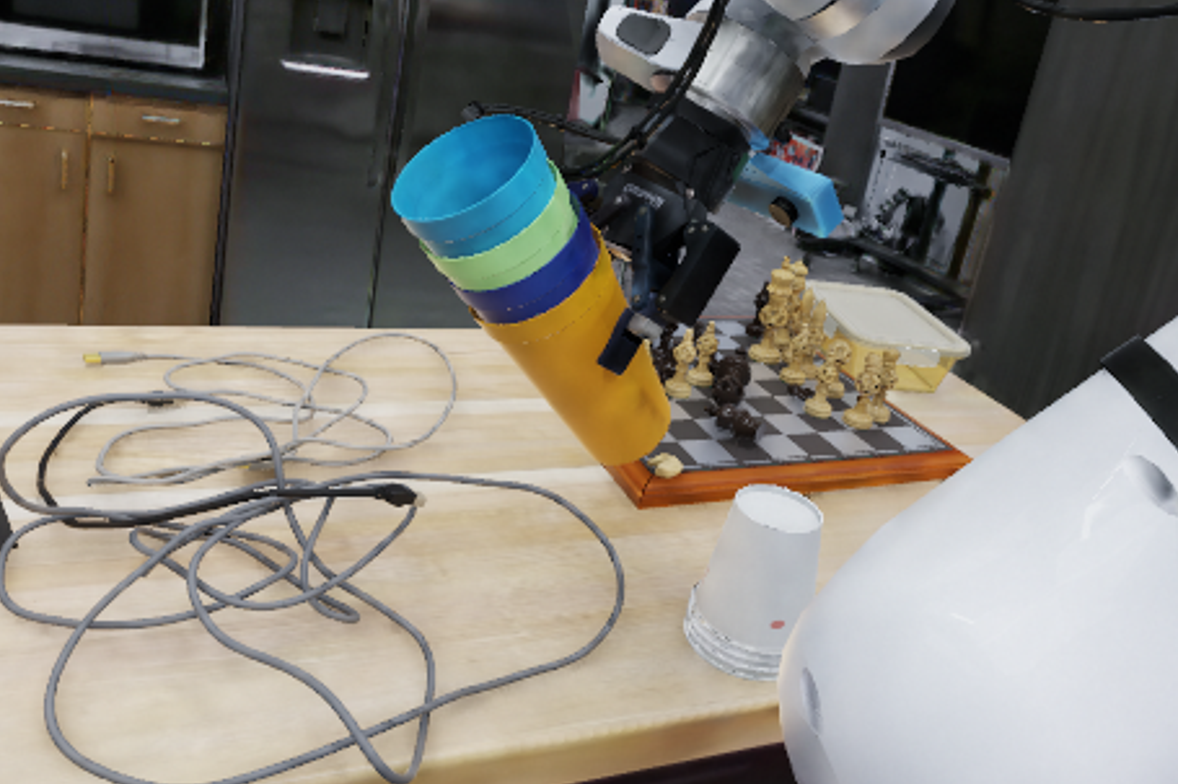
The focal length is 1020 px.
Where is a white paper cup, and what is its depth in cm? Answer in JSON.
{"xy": [744, 614], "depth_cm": 65.0}
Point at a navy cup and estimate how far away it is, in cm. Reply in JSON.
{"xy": [573, 275], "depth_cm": 56.9}
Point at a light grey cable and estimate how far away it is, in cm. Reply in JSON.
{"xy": [117, 358], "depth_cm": 90.4}
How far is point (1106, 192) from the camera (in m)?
1.378
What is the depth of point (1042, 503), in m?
0.271
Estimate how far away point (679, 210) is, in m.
0.615
